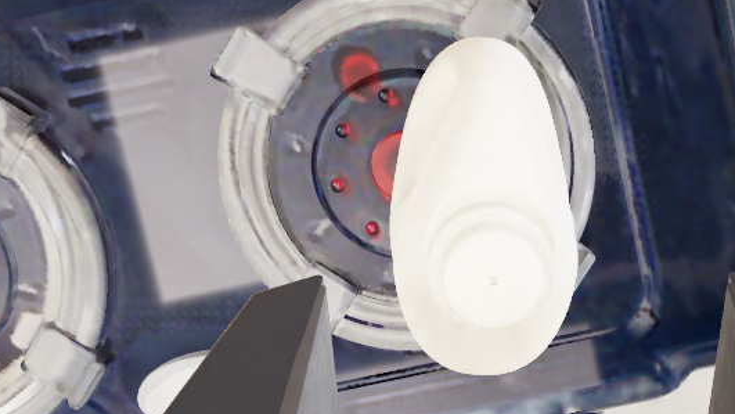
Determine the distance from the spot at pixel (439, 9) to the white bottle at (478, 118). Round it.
0.09 metres.
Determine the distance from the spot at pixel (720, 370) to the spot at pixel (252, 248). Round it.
0.13 metres.
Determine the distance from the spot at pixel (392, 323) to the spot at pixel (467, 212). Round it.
0.10 metres.
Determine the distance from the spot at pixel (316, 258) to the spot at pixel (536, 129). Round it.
0.09 metres.
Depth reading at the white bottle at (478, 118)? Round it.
0.16 metres.
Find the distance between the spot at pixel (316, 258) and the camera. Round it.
0.25 metres.
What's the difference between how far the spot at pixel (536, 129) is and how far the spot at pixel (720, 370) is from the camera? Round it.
0.02 metres.
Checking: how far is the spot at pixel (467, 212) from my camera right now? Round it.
0.15 metres.
